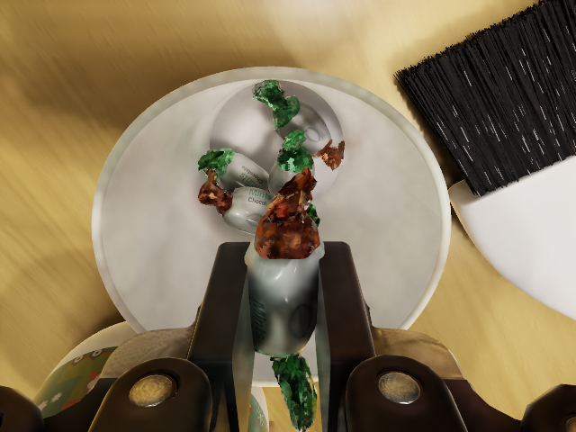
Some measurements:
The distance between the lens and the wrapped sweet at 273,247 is 77 mm.
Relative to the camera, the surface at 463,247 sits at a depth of 227 mm.
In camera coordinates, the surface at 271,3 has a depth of 179 mm.
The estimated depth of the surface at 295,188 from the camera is 77 mm.
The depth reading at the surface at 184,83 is 191 mm.
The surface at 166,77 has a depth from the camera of 190 mm.
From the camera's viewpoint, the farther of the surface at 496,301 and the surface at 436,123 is the surface at 496,301.
